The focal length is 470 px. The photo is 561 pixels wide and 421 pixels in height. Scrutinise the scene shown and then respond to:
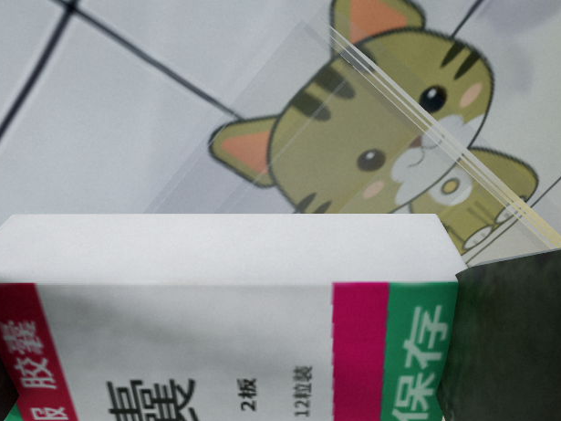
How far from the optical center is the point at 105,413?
0.078 metres

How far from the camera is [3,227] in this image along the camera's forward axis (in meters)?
0.078

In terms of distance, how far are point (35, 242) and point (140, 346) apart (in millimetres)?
23

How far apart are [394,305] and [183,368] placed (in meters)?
0.034

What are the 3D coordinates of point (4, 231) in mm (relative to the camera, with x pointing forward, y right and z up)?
(77, -45, -3)

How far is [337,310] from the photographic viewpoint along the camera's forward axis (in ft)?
0.221

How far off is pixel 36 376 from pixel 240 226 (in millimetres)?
40

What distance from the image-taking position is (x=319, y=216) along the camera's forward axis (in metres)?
0.081

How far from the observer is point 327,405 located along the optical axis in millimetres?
77

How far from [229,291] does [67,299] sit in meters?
0.023

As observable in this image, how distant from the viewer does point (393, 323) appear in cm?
6.9

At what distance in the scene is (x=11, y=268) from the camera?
0.223ft

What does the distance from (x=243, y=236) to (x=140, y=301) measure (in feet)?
0.061

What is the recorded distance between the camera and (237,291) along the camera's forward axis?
0.216 feet

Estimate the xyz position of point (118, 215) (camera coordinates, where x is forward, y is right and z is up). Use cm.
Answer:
(8.1, -2.8, -0.1)

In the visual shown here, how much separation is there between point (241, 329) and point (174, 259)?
0.56 inches

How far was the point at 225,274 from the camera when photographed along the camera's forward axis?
0.218ft

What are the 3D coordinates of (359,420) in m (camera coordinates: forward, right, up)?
(0.079, 0.013, -0.035)
